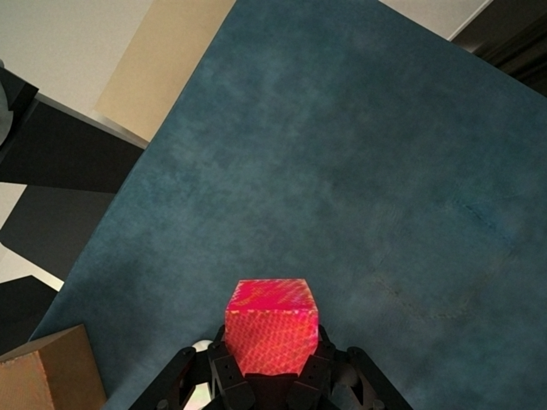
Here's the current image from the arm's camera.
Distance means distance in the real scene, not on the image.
Euclidean distance pixel 466,139 to pixel 241,58: 35 centimeters
viewer distance to pixel 408,346: 31 centimeters
pixel 60,342 camera range: 28 centimeters
nearest to cam (pixel 195,24|pixel 466,139): pixel 466,139
